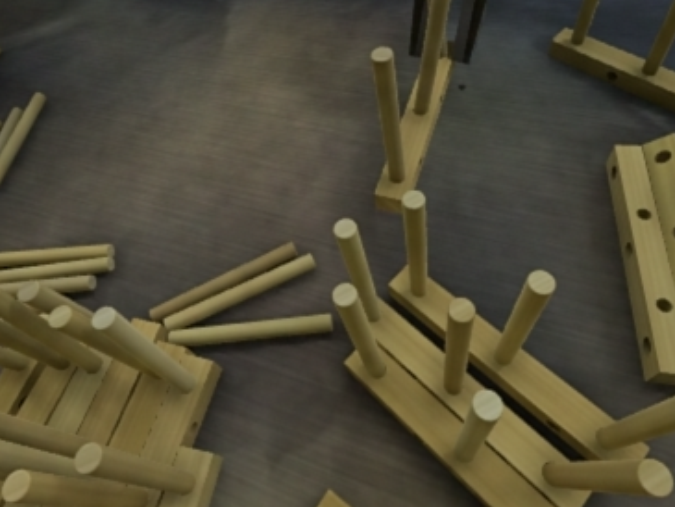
- How far from the camera would you say the finished peg rack at <392, 389> is in millimetres? Digits only.
= 247
- what is distance between the finished peg rack at <392, 389> and the spot at pixel <139, 408>
In millimetres, please. Digits only.
= 130
- How far off is the spot at pixel <505, 232> from the spot at pixel <474, 169> in millimetres? Digits only.
= 50
- Depth reading at the spot at pixel <590, 213> in millimetres? Digits only.
= 291
- Measure the straight-line distance from the spot at pixel <670, 219> to the spot at pixel <422, 141>. In millimetres, please. Digits only.
= 140
- Estimate the camera's range to the spot at pixel <670, 219>. In millimetres, please. Digits only.
= 263
